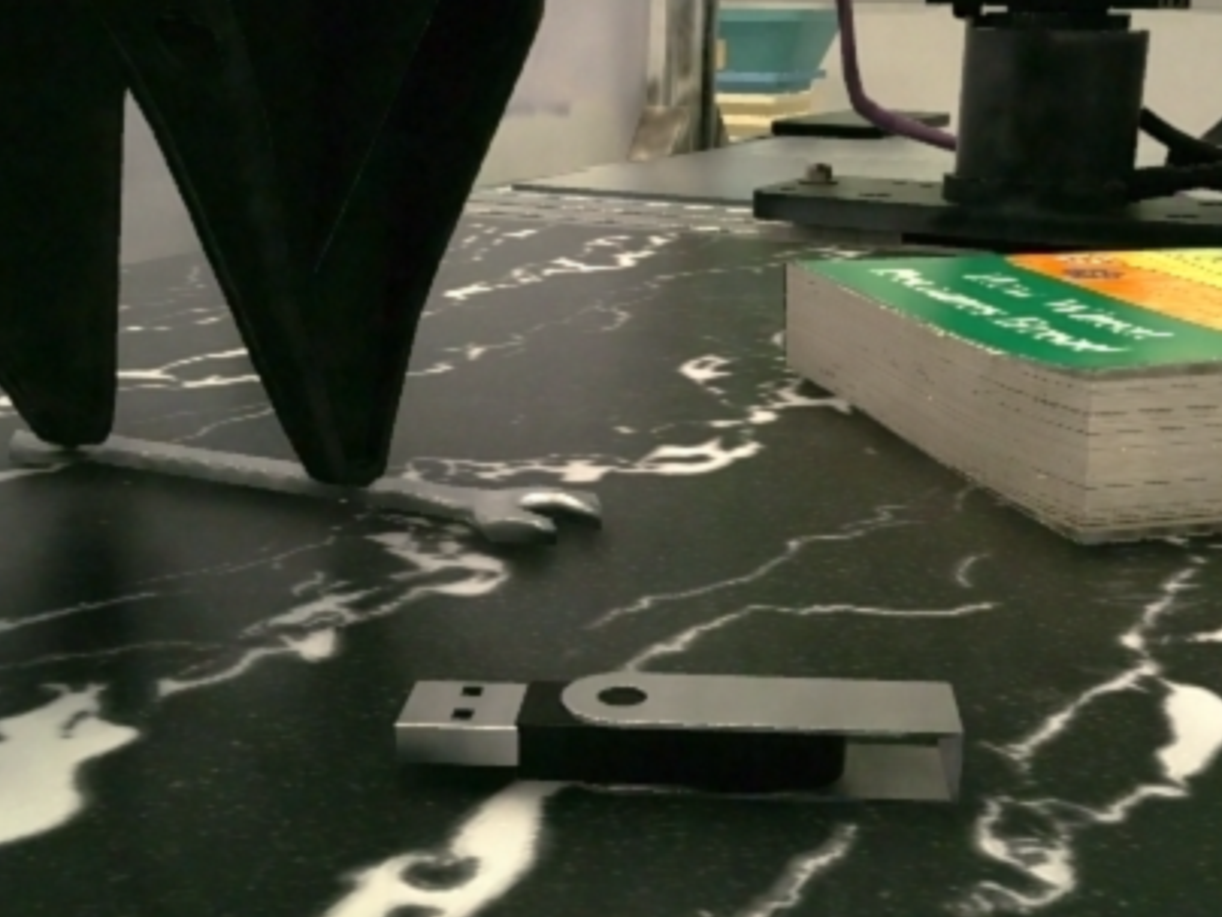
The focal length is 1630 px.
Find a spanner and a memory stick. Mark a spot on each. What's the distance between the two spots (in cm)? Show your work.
Spanner: at (533, 506), depth ≈ 25.2 cm
Memory stick: at (715, 715), depth ≈ 16.5 cm
Gap across the image ≈ 3.7 cm
Depth gap = 25.2 - 16.5 = 8.7 cm
Straight-line distance = sqrt(gap across the image^2 + depth gap^2) = sqrt(3.7^2 + 8.7^2) = 9.5 cm
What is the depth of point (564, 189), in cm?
71.6
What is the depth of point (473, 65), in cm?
23.7
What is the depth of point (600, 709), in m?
0.167
